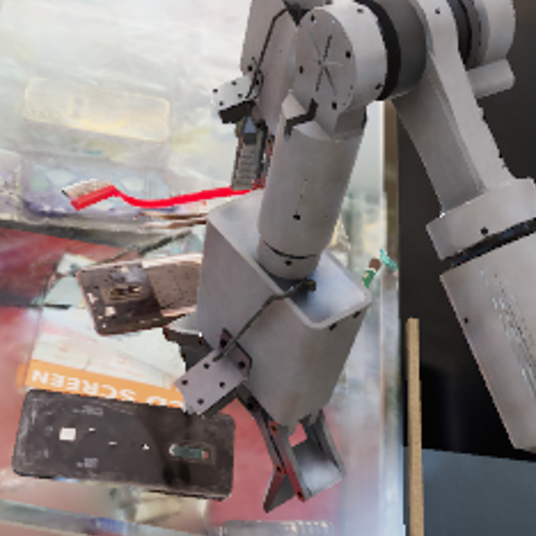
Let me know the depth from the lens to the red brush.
around 92.4 centimeters
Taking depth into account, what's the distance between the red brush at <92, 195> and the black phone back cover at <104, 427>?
around 24.3 centimeters
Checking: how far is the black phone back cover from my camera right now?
around 77.8 centimeters
